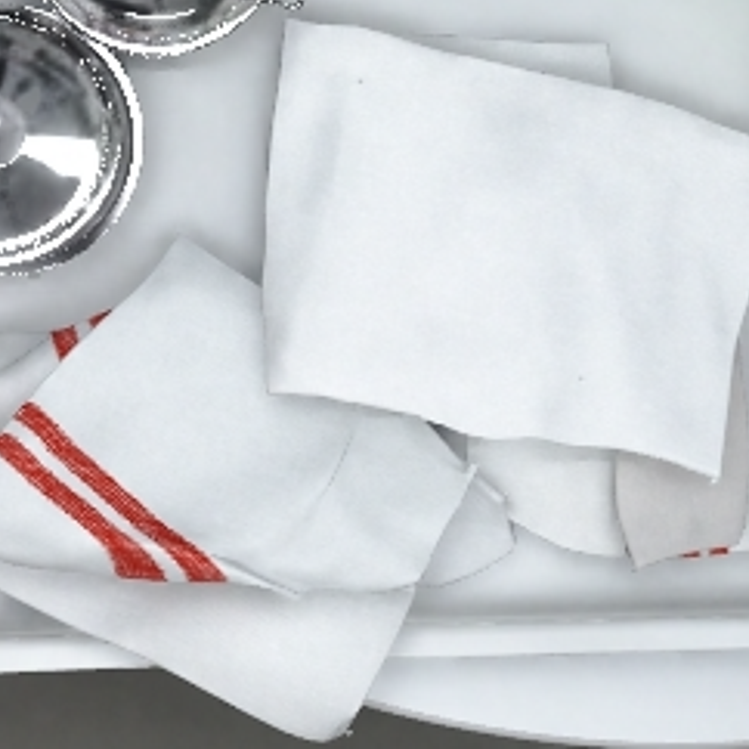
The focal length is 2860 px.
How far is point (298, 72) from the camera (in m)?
1.084
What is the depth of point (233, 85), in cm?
109.9
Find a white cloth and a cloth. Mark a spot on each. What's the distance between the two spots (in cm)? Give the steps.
White cloth: at (400, 242), depth ≈ 106.9 cm
Cloth: at (122, 475), depth ≈ 103.6 cm
Difference in the image plane ≈ 13.1 cm
Depth difference = 106.9 − 103.6 = 3.3 cm
Straight-line distance = √(difference in the image plane² + depth difference²) = √(13.1² + 3.3²) = 13.5 cm
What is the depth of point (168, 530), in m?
1.031
